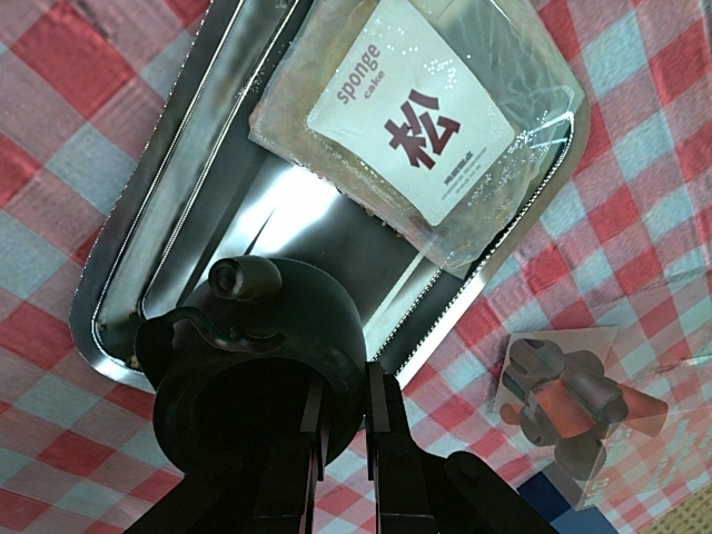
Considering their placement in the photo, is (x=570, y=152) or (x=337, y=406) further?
(x=570, y=152)

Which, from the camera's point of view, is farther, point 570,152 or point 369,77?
point 570,152

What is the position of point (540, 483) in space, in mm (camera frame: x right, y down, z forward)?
(181, 212, 295)

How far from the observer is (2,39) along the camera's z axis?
0.373 ft

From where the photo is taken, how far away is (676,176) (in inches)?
7.98

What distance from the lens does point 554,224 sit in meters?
0.196

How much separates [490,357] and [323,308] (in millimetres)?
168

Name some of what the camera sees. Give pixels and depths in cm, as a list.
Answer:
- clear package [593, 416]: 16.4 cm

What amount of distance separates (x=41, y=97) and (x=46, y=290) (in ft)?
0.291

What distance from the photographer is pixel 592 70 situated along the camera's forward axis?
0.539 ft

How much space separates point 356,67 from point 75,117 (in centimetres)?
12.3

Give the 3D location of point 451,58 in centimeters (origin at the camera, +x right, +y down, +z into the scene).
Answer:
(3.0, -6.5, 9.4)

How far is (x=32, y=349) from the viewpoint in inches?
6.20

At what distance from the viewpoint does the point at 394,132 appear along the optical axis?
9.9 cm

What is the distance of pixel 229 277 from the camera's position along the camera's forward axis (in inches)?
3.66

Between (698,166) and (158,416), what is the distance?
13.21 inches

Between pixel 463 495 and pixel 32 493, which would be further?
pixel 32 493

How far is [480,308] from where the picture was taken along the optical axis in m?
0.210
